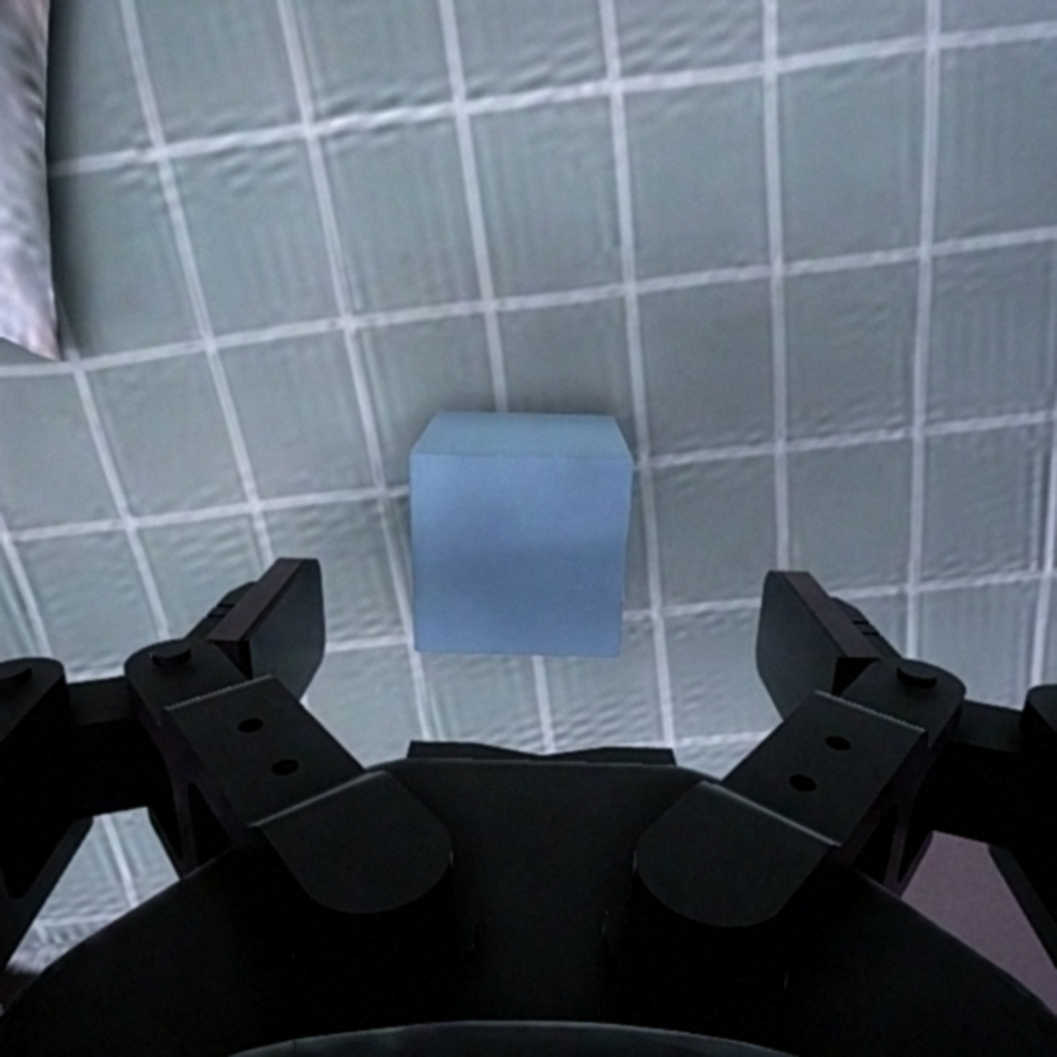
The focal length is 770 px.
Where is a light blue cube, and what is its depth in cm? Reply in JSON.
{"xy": [554, 532], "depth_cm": 17.9}
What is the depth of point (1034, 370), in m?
0.215
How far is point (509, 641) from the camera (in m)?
0.188
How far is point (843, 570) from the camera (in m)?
0.236
